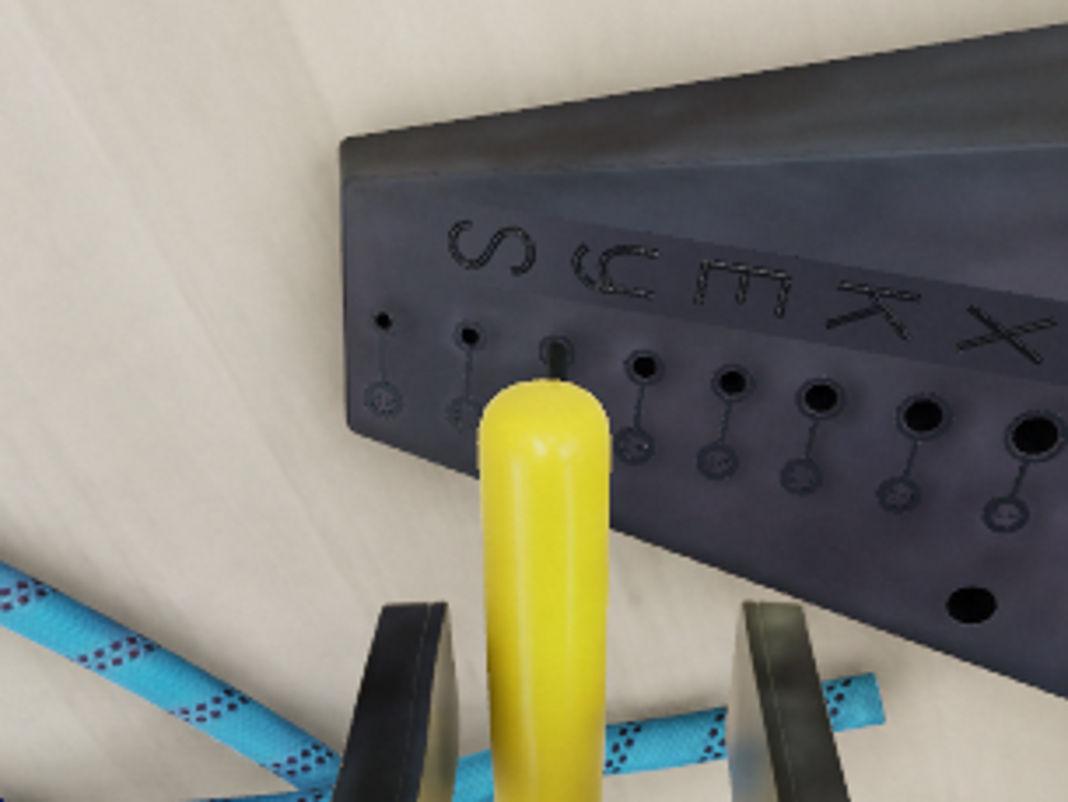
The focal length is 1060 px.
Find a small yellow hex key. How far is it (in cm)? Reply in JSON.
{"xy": [526, 481], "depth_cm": 9.4}
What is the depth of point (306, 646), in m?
0.261
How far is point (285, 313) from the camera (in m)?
0.212
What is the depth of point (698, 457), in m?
0.199
